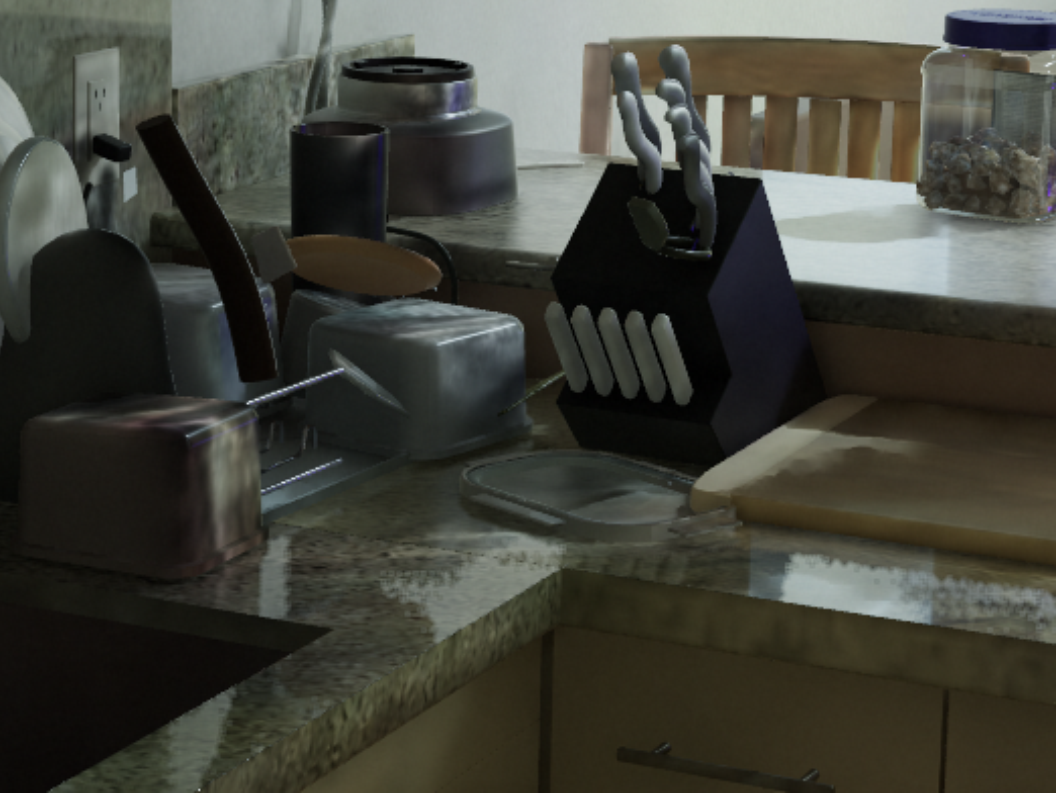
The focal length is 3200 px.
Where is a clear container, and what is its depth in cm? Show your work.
Position in the image: (974, 116)
Opposite edges: (1000, 220), (1008, 50)
Apparent size = sqrt((1008 - 1000)^2 + (220 - 50)^2) = 170 px
True size: about 14.7 cm
Distance from the camera = focal length * true size / apparent size = 3200 * 14.7 / 170 = 276.7 cm
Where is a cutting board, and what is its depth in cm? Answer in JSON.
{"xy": [899, 462], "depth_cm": 233.0}
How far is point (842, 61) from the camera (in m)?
3.405
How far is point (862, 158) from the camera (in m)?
3.410
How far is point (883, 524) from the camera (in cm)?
218.7
